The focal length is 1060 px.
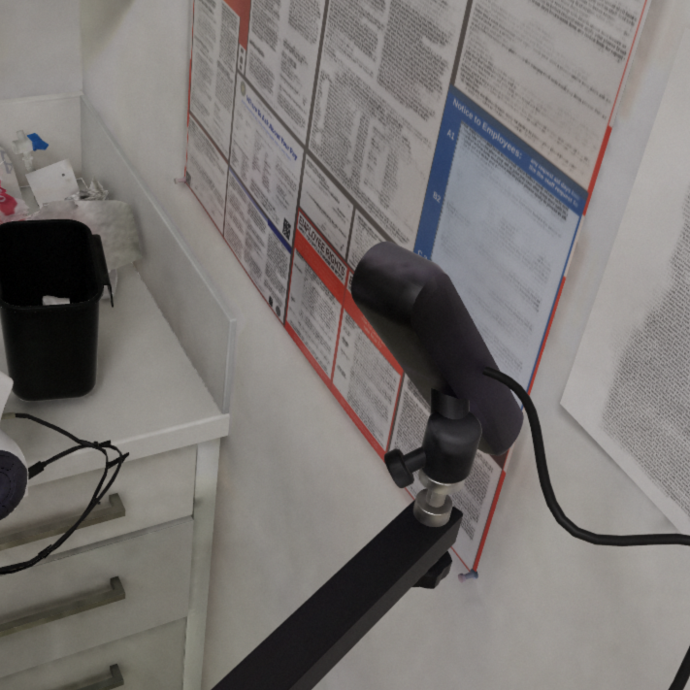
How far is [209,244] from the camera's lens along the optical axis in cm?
129.7

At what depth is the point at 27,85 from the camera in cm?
162.6

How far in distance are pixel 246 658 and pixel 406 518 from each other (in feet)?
0.362

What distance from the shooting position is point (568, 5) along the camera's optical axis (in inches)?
25.20

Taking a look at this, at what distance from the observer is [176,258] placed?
4.575ft

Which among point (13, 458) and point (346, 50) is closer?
point (346, 50)

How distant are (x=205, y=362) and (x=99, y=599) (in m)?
0.362

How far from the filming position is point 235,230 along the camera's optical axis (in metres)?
1.194

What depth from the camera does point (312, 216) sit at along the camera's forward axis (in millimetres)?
1002

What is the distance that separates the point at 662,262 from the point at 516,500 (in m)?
0.258

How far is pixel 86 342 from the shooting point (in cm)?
127.3

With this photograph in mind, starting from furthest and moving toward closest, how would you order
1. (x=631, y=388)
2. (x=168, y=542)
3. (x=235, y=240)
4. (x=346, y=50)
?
(x=168, y=542) > (x=235, y=240) > (x=346, y=50) > (x=631, y=388)

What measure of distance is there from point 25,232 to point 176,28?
0.332 meters

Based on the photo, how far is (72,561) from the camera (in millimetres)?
1408

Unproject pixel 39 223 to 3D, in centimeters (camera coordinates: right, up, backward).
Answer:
(-39.5, 15.7, -135.1)

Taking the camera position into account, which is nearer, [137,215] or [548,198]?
[548,198]

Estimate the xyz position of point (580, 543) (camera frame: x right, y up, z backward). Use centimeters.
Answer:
(16.4, -13.9, -75.1)
